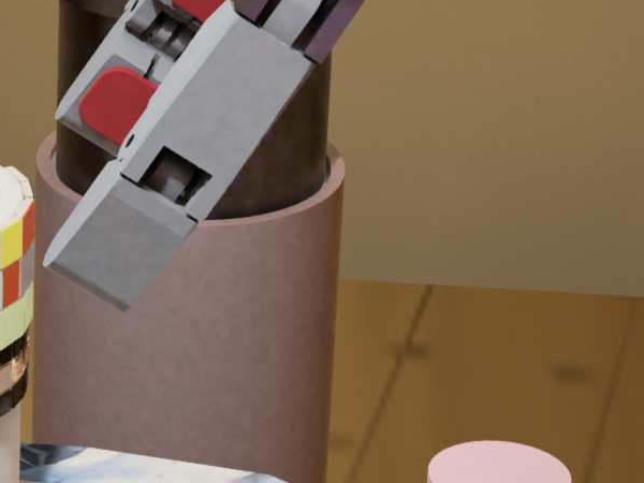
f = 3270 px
Q: How far is the spot at pixel (117, 32) from me, looking through this camera in m? No need to be exact.
A: The depth is 1.3 m.
Q: Could you estimate how far the spot at pixel (15, 370) is from the camera in m? No need to be exact.
A: That's 1.3 m.
Q: Between the spot at pixel (172, 453) and the spot at pixel (106, 78), which is further from where the shot was taken?
A: The spot at pixel (172, 453) sits farther back.
Q: How far is the spot at pixel (172, 453) from the spot at pixel (106, 78) in m? No need to be exact.
A: approx 0.4 m
Q: Has the spot at pixel (119, 136) got more than 3.1 m of space between it and the camera?
A: nope
